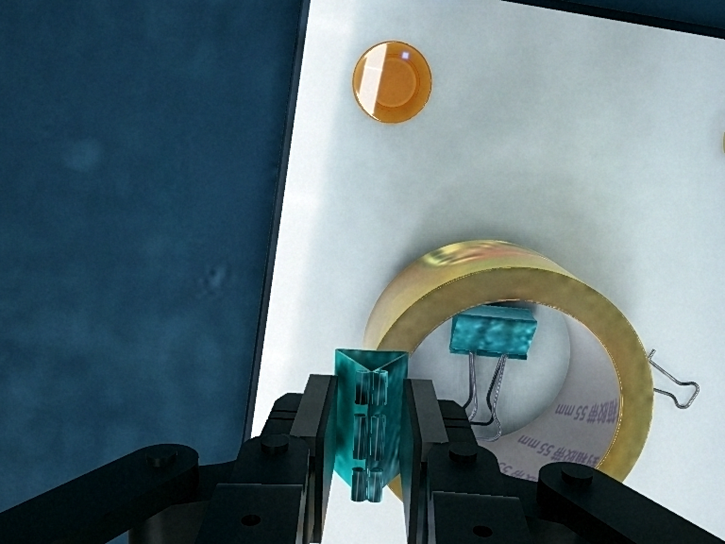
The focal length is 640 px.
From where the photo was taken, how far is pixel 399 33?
243 millimetres

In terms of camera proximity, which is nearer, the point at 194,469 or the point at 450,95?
the point at 194,469

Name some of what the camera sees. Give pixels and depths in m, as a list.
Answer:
- orange button [390,66]: 0.239 m
- teal binder clip [479,332]: 0.257 m

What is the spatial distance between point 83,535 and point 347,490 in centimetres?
20.7

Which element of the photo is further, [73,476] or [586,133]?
[73,476]

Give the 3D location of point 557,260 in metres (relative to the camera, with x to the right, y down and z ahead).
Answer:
(0.080, -0.005, 0.261)

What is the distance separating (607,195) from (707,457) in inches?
4.97

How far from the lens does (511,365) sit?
27.1 cm

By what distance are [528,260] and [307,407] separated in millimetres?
116

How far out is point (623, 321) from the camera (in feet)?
0.691

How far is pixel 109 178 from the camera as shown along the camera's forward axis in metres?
0.260

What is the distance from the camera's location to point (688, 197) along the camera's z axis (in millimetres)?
256

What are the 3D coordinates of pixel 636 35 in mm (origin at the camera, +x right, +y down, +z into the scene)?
(104, -90, 243)

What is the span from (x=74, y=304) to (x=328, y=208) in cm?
11.6

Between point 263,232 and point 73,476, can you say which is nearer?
point 263,232

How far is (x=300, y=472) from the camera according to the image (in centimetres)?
10.4

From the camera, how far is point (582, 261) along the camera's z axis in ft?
0.857

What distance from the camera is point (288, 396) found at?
14.9 centimetres
